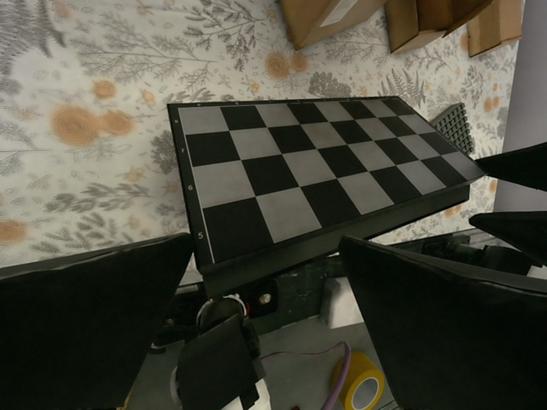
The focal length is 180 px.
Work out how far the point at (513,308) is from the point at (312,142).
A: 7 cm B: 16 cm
B
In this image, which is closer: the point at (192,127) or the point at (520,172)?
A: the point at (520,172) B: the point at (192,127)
B
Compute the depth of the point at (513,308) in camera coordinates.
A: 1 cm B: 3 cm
B
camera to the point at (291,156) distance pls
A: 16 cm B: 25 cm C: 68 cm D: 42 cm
A
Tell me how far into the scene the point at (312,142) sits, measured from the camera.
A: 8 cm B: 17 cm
B
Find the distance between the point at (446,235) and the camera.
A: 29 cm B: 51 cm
B
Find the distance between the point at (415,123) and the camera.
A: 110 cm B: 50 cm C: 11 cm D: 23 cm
D
